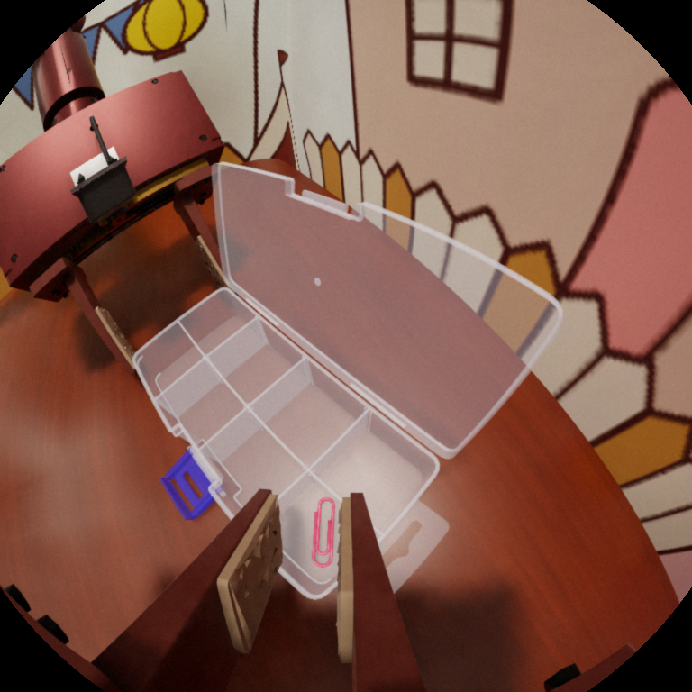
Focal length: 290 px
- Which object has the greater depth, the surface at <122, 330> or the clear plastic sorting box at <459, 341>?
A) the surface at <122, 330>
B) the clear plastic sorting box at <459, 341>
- A) the surface at <122, 330>
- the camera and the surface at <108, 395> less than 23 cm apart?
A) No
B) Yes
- B) Yes
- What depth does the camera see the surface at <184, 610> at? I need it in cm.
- 2.3 cm
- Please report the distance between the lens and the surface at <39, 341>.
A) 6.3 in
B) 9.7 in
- A) 6.3 in
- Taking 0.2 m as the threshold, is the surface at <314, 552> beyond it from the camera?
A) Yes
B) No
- B) No
